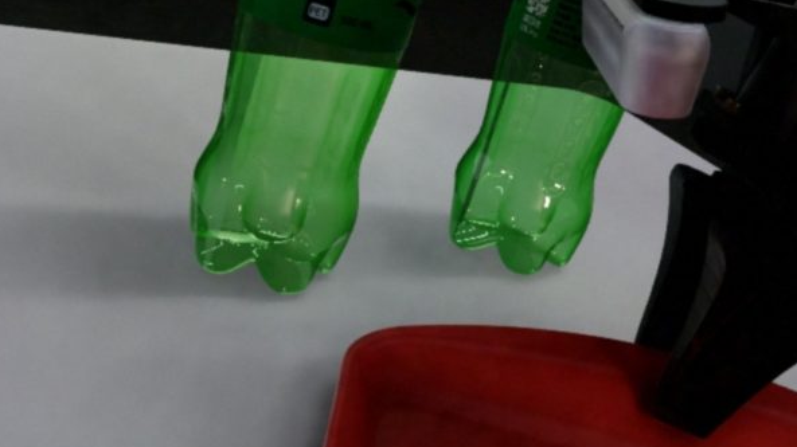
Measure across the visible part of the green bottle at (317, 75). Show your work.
Physical size ≈ 5.8 cm
Opposite edges: (230, 49), (387, 96)
Size in pixels = sqrt((387 - 230)^2 + (96 - 49)^2) = 164 px
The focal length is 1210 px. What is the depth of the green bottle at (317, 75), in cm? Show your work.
Distance from the camera = focal length * physical size / size in pixels = 1210 * 5.8 / 164 = 42.8 cm
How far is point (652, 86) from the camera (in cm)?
32.2
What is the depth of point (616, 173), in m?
0.710
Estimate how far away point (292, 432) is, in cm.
36.5
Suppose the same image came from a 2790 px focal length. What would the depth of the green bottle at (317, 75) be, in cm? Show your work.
Distance from the camera = focal length * physical size / size in pixels = 2790 * 5.8 / 164 = 98.7 cm
